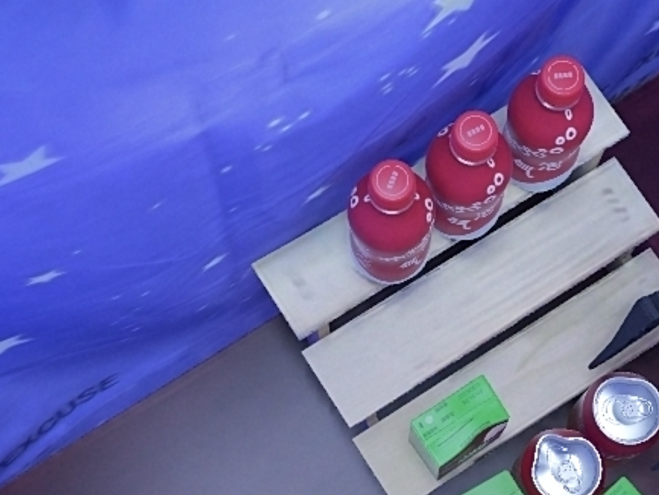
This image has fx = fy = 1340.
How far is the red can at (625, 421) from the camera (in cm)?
102.5
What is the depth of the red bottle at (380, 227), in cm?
87.2
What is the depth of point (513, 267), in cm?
105.5
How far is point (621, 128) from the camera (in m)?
1.021
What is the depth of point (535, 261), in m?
1.057
